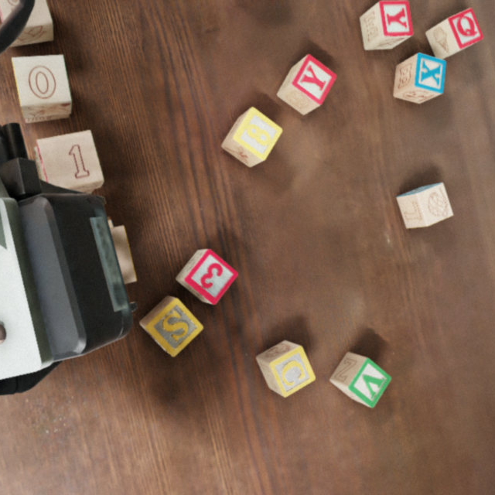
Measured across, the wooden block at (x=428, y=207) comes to 4.0 cm.
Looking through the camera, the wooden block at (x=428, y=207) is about 44.3 cm away.
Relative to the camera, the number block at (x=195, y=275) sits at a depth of 37.8 cm.
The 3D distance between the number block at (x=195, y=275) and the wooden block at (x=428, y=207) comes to 20.7 cm.
